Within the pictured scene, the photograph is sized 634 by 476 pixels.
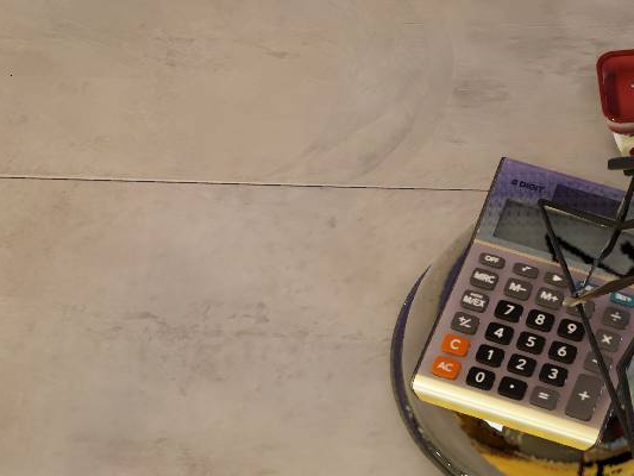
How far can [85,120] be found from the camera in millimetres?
1646

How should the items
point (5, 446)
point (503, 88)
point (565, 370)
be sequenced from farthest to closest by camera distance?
point (503, 88) → point (5, 446) → point (565, 370)

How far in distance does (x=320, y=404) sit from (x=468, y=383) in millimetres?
130

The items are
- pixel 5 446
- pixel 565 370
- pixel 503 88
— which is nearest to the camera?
pixel 565 370

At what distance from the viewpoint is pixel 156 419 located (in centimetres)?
152.9

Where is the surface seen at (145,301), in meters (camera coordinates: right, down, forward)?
(-0.096, 0.036, 1.573)

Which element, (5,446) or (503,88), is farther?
(503,88)

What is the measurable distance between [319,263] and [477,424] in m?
0.164

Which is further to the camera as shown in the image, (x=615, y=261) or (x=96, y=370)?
(x=96, y=370)

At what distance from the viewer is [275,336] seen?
1.553 metres

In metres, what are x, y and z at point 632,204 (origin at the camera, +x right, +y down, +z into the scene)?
(0.164, -0.018, 1.462)

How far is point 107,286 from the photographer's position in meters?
1.580

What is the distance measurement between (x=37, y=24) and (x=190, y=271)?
0.207 metres

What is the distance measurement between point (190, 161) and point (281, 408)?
6.94 inches

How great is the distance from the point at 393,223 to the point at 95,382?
0.192 metres

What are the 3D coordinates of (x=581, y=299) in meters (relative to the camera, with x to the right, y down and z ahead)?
(0.122, 0.028, 1.297)

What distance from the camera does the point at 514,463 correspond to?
1462 millimetres

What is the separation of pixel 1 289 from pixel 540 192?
0.320 metres

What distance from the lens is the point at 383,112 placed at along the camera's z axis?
163.3cm

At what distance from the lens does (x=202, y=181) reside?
63.60 inches

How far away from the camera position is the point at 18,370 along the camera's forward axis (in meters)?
1.554

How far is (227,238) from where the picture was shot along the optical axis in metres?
1.592

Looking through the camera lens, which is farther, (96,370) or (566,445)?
(96,370)
